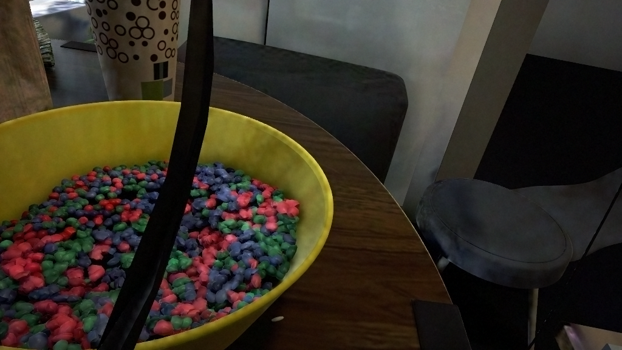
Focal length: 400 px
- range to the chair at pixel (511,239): 51 inches.
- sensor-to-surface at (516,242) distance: 51 inches.
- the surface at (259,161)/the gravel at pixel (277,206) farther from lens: The surface at (259,161).
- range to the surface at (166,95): 15 inches.
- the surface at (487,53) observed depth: 65 inches.
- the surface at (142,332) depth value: 6 inches.
